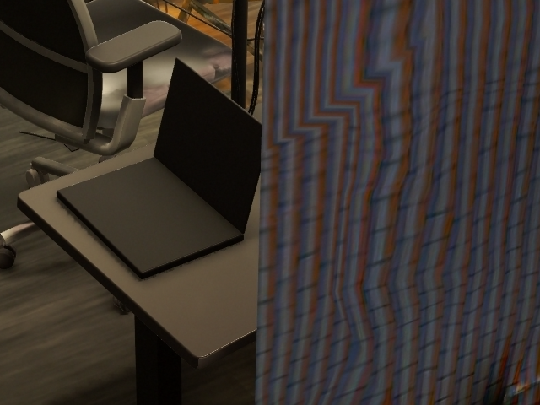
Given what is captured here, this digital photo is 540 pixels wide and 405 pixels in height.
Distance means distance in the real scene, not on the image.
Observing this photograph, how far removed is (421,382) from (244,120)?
889 millimetres

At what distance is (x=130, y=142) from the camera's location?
4.130 meters

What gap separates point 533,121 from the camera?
2514mm

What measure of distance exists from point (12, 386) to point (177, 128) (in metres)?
0.941

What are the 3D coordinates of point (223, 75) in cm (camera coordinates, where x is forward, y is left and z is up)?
(435.8, 11.8, 32.1)

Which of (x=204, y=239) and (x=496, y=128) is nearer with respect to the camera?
(x=496, y=128)

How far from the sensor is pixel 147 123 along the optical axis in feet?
16.941

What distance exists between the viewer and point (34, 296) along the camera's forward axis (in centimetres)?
445.2

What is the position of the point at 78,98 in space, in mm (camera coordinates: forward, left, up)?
(4114, 458, 249)

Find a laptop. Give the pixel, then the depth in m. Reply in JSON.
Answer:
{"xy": [209, 205], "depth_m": 3.508}

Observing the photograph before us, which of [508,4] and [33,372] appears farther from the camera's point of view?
[33,372]

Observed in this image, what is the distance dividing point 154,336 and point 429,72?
132.7 centimetres

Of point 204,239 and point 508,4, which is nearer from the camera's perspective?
point 508,4

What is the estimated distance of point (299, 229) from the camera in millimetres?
2337

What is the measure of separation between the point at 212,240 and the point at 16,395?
958 millimetres

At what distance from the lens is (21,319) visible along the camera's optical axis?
4373 mm

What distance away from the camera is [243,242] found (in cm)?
343.6

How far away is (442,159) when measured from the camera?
2437 mm
